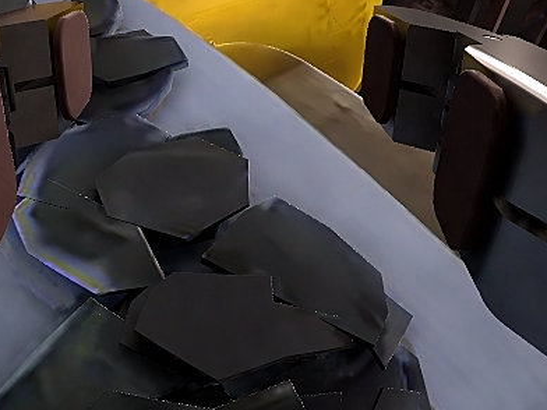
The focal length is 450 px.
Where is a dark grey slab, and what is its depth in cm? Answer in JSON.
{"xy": [145, 193], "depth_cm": 16.7}
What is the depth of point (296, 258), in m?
0.151
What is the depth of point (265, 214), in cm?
16.4
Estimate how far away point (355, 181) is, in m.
0.200
